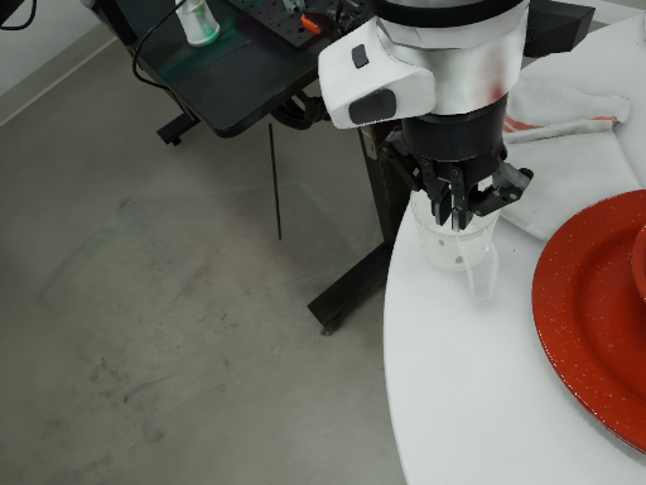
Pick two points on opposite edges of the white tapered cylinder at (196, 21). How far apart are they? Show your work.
Real size ≈ 4.4 cm
Edges: (184, 28), (211, 15)
Apparent size = √((211 - 184)² + (28 - 15)²) = 30 px
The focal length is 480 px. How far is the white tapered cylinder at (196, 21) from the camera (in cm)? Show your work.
Depth = focal length · real size / apparent size = 480 · 4.4 / 30 = 70.4 cm
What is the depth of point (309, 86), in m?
1.856
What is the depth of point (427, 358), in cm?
46.1
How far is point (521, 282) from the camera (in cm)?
48.0
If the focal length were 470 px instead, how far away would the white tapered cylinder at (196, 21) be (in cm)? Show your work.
Depth = focal length · real size / apparent size = 470 · 4.4 / 30 = 68.9 cm
